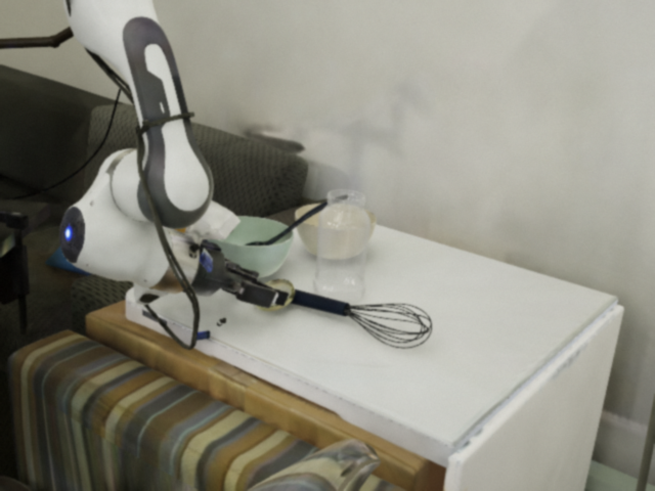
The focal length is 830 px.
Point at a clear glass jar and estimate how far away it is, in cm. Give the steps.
Position in the image: (346, 218)
Opposite edges: (317, 243), (367, 247)
Size in pixels = sqrt((367 - 317)^2 + (247 - 243)^2) = 50 px
Physical size: about 7.9 cm
Distance = focal length * physical size / size in pixels = 830 * 7.9 / 50 = 131.1 cm
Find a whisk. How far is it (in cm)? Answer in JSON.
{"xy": [318, 301], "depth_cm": 127.4}
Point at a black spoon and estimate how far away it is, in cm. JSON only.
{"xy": [292, 227], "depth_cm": 141.6}
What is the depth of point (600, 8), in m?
1.544
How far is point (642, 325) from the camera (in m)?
1.644
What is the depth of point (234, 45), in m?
2.106
